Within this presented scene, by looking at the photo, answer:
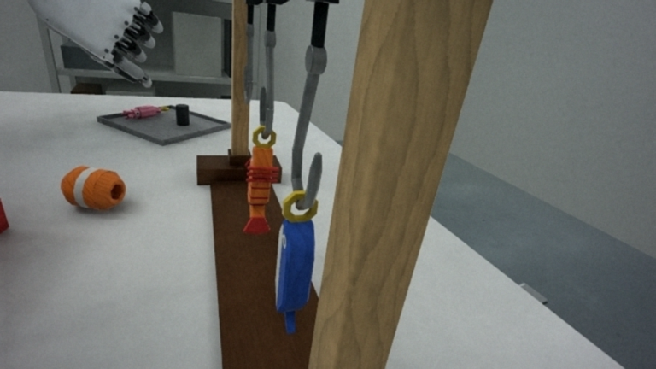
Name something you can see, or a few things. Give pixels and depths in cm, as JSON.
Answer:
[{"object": "float", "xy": [77, 189], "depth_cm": 26.0}, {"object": "prawn", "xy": [260, 190], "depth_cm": 21.6}, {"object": "sardine", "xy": [299, 278], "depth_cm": 14.1}, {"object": "tray", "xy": [169, 132], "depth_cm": 45.5}, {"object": "squid", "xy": [149, 110], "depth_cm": 49.4}]

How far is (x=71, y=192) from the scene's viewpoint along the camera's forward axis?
0.261 metres

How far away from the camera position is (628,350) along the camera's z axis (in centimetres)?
119.0

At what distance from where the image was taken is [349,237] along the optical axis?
71mm

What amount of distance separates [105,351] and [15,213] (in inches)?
6.58

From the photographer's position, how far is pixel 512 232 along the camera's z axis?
1.853 metres

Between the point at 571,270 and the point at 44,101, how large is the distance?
197.6cm

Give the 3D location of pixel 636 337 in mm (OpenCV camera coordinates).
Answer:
(1134, 563, 1252)

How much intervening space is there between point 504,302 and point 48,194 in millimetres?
372

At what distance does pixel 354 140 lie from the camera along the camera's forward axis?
0.067 m

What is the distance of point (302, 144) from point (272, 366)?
0.112 meters

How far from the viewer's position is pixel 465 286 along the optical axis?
250mm

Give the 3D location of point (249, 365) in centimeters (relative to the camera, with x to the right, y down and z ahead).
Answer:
(-3.8, 8.9, 16.7)

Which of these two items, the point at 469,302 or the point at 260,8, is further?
the point at 260,8

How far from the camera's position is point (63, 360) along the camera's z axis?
16.2 cm

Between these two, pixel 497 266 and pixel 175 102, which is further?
pixel 497 266

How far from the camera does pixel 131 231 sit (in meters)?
0.258

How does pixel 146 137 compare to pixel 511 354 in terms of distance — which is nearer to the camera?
pixel 511 354
